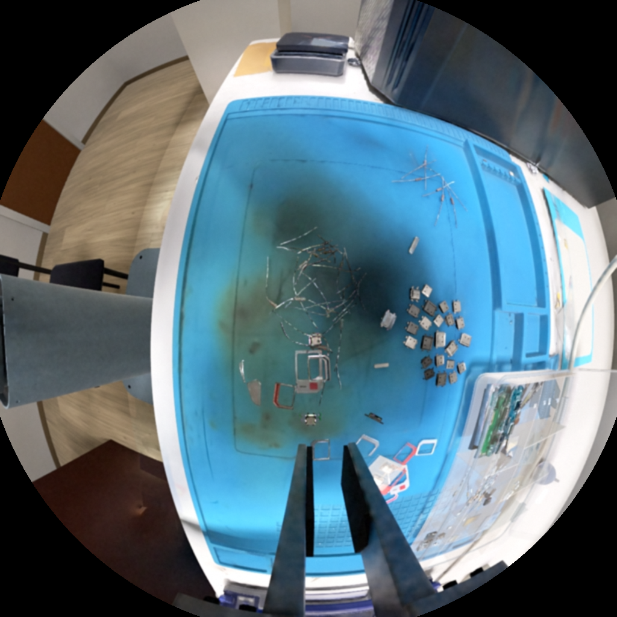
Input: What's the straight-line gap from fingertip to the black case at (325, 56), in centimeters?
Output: I estimate 34.5 centimeters.
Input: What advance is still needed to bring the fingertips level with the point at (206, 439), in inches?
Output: Close to 0.8 inches.
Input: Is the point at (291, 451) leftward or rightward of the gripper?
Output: I'd say left.
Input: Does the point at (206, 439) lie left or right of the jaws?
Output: Left!
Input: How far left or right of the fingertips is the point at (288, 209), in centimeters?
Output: Close to 2.2 centimeters left.
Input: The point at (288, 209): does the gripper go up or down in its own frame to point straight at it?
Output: Move up.
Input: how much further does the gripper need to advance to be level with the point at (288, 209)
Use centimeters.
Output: It's 2.2 centimeters.
